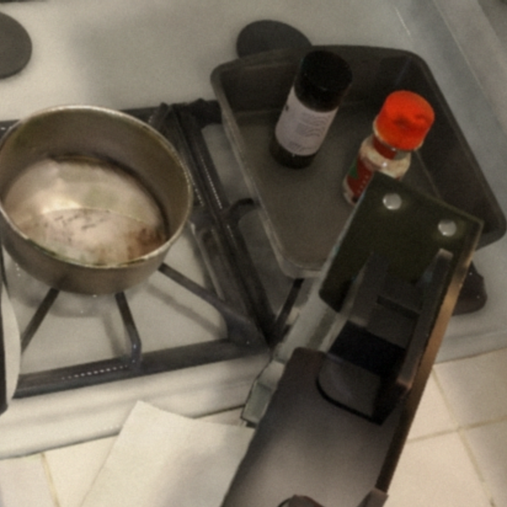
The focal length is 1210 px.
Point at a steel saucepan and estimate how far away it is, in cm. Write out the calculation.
Location: (59, 166)
Endpoints: (84, 104), (106, 295)
Span in the image = sqrt((106 - 84)^2 + (295 - 104)^2) = 192 px
Real span: about 16.1 cm
Depth = focal length * real span / span in the image = 1210 * 16.1 / 192 = 101.5 cm
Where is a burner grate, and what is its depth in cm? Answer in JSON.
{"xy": [128, 364], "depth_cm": 95.6}
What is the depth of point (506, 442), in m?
1.013
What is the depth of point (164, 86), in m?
1.128
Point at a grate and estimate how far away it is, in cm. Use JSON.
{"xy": [229, 220], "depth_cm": 105.6}
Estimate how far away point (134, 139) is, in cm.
99.9
